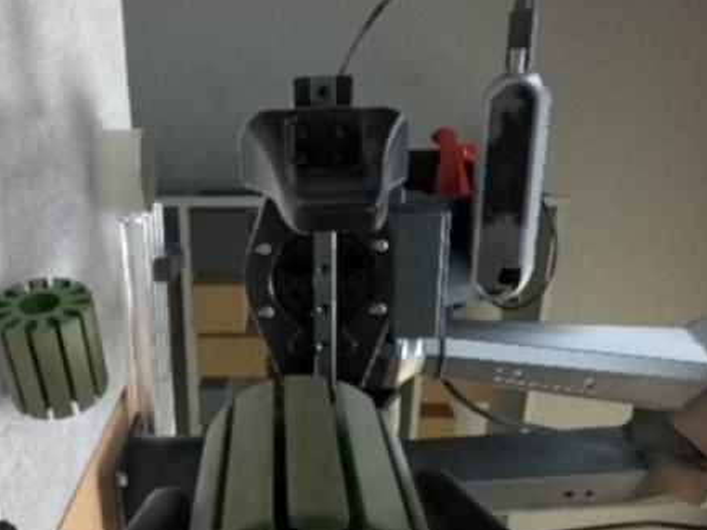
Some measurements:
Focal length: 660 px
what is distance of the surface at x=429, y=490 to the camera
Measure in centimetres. 10.6
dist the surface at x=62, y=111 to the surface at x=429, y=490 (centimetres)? 29.5
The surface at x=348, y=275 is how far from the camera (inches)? 10.0
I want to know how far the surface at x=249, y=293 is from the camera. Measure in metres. 0.251
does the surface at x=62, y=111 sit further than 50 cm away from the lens No.
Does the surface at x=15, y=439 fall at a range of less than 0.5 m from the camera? Yes.
